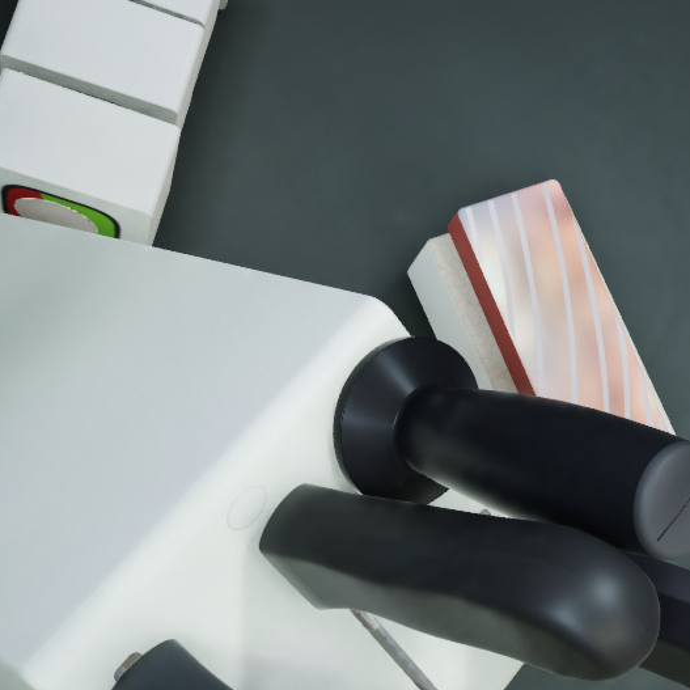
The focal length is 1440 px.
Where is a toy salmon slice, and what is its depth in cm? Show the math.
Position in the image: (540, 307)
Edge pixels: (499, 348), (610, 299)
Apparent size = √((610 − 499)² + (348 − 299)²) = 121 px
True size ≈ 2.7 cm
Depth = focal length × true size / apparent size = 1440 × 2.7 / 121 = 32.1 cm
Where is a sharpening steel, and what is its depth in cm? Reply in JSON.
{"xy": [574, 462], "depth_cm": 16.7}
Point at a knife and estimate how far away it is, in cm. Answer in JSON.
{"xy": [490, 572], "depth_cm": 16.0}
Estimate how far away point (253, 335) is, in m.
0.207
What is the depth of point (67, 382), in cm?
22.4
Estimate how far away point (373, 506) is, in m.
0.180
